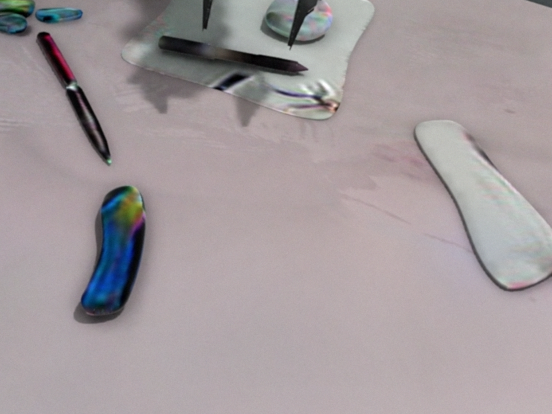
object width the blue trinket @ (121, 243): 2.7 cm.
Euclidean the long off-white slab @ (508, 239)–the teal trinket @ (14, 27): 46.5 cm.
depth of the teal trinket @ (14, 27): 63.3 cm.
